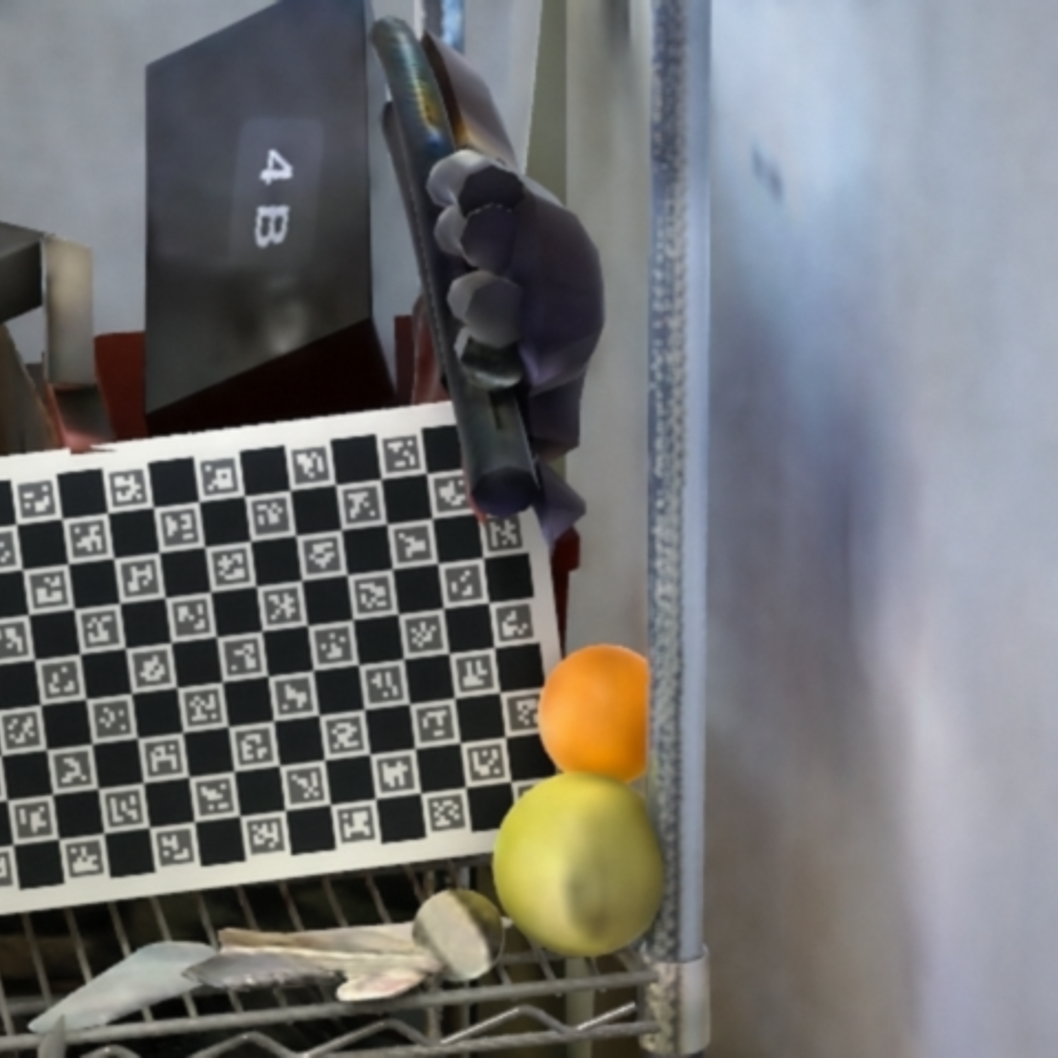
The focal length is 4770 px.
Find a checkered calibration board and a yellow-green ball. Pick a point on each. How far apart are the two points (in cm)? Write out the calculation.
Checkered calibration board: pixel (351, 721), depth ~ 212.5 cm
Yellow-green ball: pixel (591, 898), depth ~ 207.6 cm
Gap across the image ~ 12.9 cm
Depth gap = 212.5 - 207.6 = 4.9 cm
Straight-line distance = sqrt(gap across the image**2 + depth gap**2) = sqrt(12.9**2 + 4.9**2) = 13.8 cm
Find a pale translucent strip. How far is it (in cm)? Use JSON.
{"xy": [100, 1006], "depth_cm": 208.0}
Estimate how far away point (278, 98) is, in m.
2.292
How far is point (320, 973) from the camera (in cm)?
208.5
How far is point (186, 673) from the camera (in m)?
2.119
